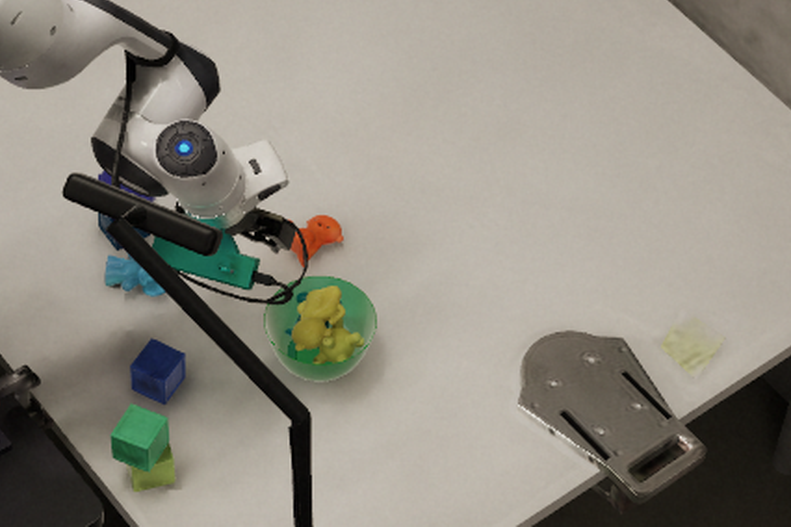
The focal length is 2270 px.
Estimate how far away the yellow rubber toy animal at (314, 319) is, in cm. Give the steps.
Physical size ≈ 9.4 cm
Endpoints: (295, 343), (339, 290)
Size in the image = √((339 − 295)² + (343 − 290)²) = 69 px
Depth = focal length × physical size ÷ size in the image = 2270 × 9.4 ÷ 69 = 309.2 cm
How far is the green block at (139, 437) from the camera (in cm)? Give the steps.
Physical size ≈ 7.6 cm
Endpoints: (128, 465), (150, 411)
Size in the image = √((150 − 128)² + (465 − 411)²) = 58 px
Depth = focal length × physical size ÷ size in the image = 2270 × 7.6 ÷ 58 = 297.4 cm
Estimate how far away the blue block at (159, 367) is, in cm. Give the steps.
Physical size ≈ 7.5 cm
Endpoints: (145, 397), (170, 347)
Size in the image = √((170 − 145)² + (397 − 347)²) = 56 px
Depth = focal length × physical size ÷ size in the image = 2270 × 7.5 ÷ 56 = 304.0 cm
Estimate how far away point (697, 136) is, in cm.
348.2
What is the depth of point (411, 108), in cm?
345.4
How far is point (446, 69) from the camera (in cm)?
351.8
